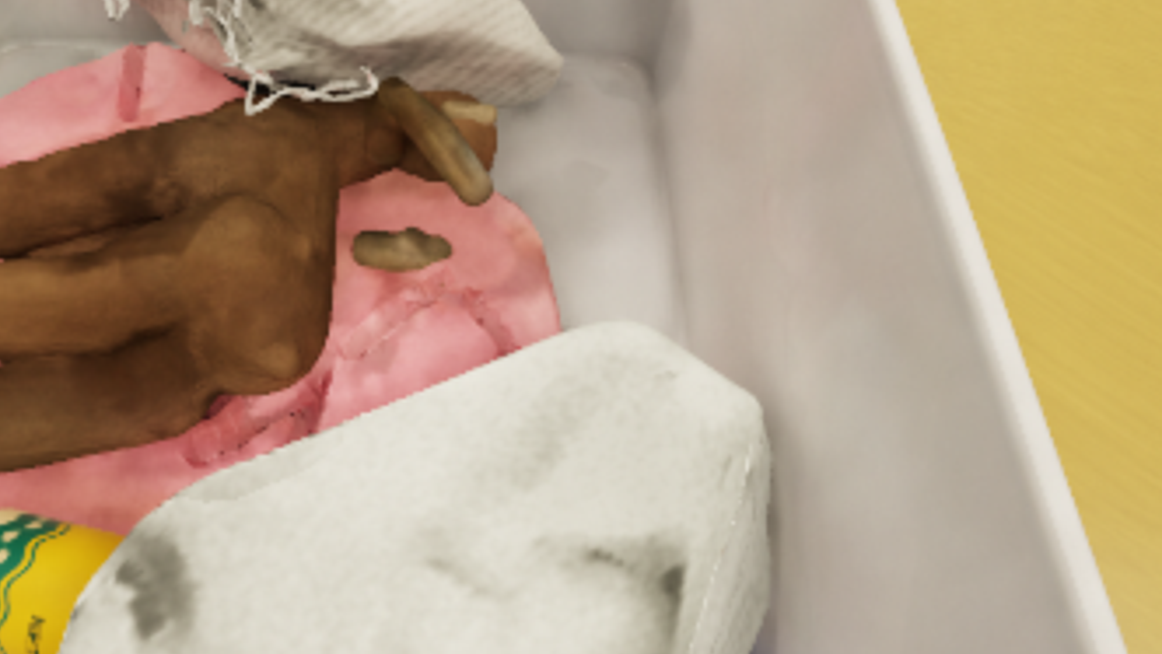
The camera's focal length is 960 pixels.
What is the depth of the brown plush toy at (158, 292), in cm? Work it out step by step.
True size ≈ 8.8 cm
Edge pixels: (119, 133), (192, 426)
Size in the image = sqrt((192 - 119)^2 + (426 - 133)^2) = 302 px
Distance = focal length * true size / size in the image = 960 * 8.8 / 302 = 28.0 cm
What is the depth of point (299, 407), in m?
0.289
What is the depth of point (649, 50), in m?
0.389
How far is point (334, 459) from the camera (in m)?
0.233
